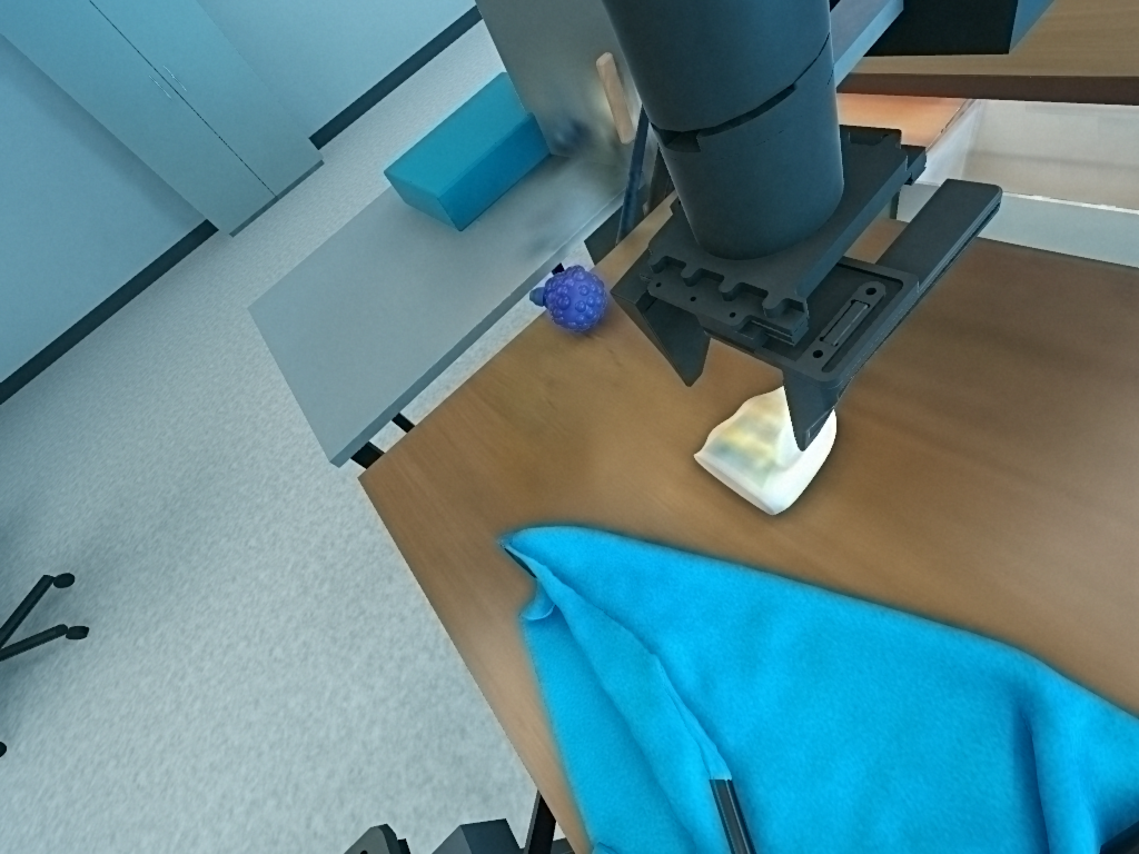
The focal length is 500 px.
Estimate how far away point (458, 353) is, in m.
0.71
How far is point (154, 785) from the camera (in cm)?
128.1
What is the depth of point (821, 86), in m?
0.15
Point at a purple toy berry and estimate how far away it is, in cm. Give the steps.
Pixel: (586, 295)
Edge pixels: (552, 276), (597, 320)
Size in pixels = √((597 - 552)² + (320 - 276)²) = 63 px
Physical size ≈ 5.3 cm
Depth = focal length × physical size / size in pixels = 500 × 5.3 / 63 = 42.1 cm
